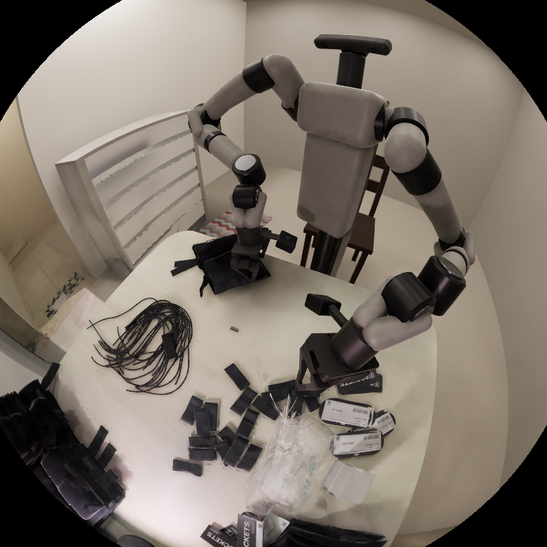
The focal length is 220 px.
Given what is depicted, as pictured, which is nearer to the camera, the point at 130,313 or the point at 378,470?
the point at 378,470

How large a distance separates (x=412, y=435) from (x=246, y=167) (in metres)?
0.68

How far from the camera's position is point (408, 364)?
41.6 centimetres

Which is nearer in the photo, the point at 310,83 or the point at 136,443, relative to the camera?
the point at 136,443

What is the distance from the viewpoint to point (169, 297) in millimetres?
518

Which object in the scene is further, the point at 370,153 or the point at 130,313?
the point at 130,313

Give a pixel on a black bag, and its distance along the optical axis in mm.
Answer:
(215, 250), 595 mm

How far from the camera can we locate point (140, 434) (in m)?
0.29

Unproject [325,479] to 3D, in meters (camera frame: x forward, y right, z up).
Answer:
(0.253, 0.094, -0.371)

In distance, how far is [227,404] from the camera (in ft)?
1.18

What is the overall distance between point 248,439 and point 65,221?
1773mm

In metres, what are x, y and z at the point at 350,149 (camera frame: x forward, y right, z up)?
(0.413, 0.174, 0.283)

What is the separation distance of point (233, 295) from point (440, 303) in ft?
1.47

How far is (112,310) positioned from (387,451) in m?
0.75

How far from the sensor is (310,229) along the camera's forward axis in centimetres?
122.7

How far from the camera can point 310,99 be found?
36.6cm

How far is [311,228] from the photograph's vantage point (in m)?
1.23

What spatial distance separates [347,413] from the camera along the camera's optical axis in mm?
347
